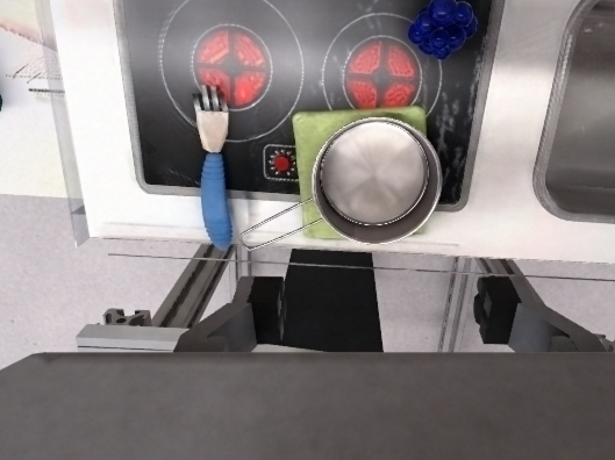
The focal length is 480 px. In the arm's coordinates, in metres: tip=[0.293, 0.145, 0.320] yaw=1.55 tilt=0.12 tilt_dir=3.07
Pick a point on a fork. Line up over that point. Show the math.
Fork: pixel (214, 178)
Where the gripper would land: (360, 144)
Offset right in the picture ≈ -0.118 m
Offset up in the picture ≈ -0.025 m
Picture right, in the arm's axes = (cos(yaw), sin(yaw)) = (cos(1.55), sin(1.55)) = (0.021, 1.000)
Picture up, in the arm's axes = (-sin(yaw), cos(yaw)) = (-1.000, 0.021)
Move = offset right × picture right + offset up × picture up = -0.118 × (0.021, 1.000) + (-0.025) × (-1.000, 0.021) = (0.023, -0.119) m
New position = tip + move = (0.293, 0.145) + (0.023, -0.119) = (0.316, 0.026) m
Distance to move = √(0.023² + (-0.119)²) = 0.121 m
Lined up before the move (within 0.02 m)? 0.121 ≥ 0.02, so no
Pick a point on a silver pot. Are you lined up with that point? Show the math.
Silver pot: pixel (388, 200)
Where the gripper would land: (360, 144)
Offset right in the picture ≈ 0.024 m
Offset up in the picture ≈ -0.046 m
Picture right, in the arm's axes = (cos(yaw), sin(yaw)) = (cos(1.55), sin(1.55)) = (0.021, 1.000)
Picture up, in the arm's axes = (-sin(yaw), cos(yaw)) = (-1.000, 0.021)
Move = offset right × picture right + offset up × picture up = 0.024 × (0.021, 1.000) + (-0.046) × (-1.000, 0.021) = (0.047, 0.023) m
New position = tip + move = (0.293, 0.145) + (0.047, 0.023) = (0.340, 0.168) m
Distance to move = √(0.047² + 0.023²) = 0.052 m
Lined up (within 0.02 m)? 0.052 ≥ 0.02, so no
